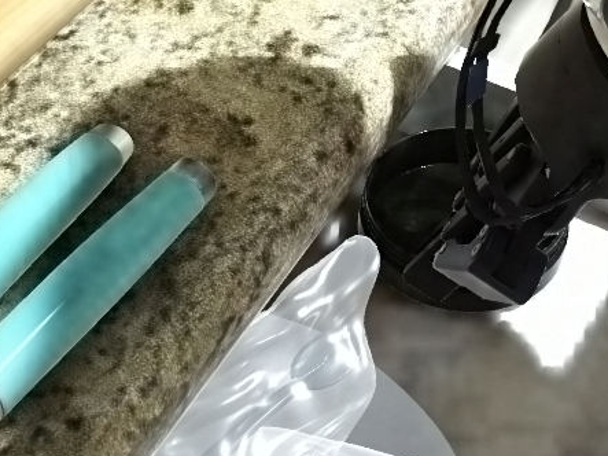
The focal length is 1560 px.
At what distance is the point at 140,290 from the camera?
54.5 centimetres

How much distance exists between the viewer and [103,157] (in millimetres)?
564

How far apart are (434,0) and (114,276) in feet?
0.713

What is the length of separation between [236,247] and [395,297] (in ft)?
0.548

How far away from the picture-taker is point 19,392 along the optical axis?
19.57 inches

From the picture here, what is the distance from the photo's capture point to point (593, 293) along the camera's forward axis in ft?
2.367

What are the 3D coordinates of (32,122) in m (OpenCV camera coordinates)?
(-0.102, -0.040, 0.601)

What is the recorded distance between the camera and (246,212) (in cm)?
57.3

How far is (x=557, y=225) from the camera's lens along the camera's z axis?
594 millimetres

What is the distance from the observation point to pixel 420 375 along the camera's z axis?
68.3 centimetres

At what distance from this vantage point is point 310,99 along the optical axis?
24.32 inches

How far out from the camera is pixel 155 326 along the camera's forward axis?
1.753ft

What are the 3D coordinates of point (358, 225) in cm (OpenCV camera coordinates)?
(2.6, -0.1, 73.2)

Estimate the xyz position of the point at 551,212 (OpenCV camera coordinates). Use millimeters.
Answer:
(95, -6, 597)
